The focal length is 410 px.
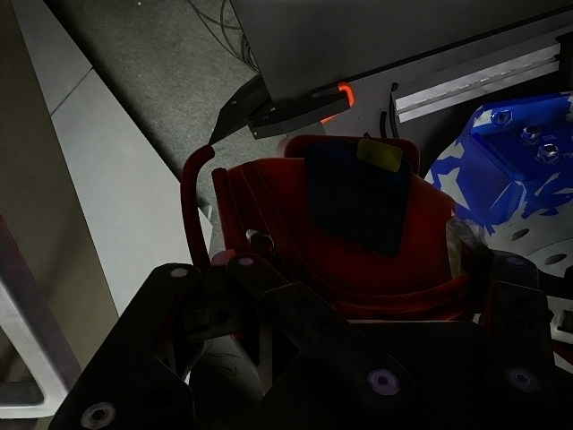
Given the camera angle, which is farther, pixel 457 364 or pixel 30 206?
pixel 30 206

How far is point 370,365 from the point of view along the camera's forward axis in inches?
3.02

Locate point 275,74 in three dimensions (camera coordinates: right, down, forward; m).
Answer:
(-0.011, -0.140, 0.411)

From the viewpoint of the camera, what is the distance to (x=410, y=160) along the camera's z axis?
0.534 ft

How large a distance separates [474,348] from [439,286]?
45 mm

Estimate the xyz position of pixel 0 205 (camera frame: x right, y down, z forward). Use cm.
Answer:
(-9.5, -0.3, 13.7)

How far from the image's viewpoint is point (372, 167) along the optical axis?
0.142 m

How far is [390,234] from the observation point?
0.134 m

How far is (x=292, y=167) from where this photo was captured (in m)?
0.145

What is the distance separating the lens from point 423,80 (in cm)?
39.9

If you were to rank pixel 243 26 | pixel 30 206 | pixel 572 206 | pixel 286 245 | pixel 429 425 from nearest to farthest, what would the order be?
pixel 429 425 → pixel 286 245 → pixel 30 206 → pixel 572 206 → pixel 243 26

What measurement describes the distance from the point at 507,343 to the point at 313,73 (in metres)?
0.368

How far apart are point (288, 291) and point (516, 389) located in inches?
1.94

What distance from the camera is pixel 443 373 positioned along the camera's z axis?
8.4 centimetres

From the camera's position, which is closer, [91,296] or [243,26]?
[91,296]

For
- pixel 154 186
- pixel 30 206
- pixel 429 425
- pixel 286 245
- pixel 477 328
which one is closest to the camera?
pixel 429 425

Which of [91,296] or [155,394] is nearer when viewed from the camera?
[155,394]

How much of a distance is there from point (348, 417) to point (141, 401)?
0.122 ft

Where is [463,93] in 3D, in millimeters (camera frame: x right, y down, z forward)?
(167, -114, 388)

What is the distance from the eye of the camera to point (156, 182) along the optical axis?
1.172 meters

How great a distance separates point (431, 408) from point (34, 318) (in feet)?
0.306

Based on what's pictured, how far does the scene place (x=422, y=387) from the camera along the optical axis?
80 mm

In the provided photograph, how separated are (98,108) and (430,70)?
88.4 cm
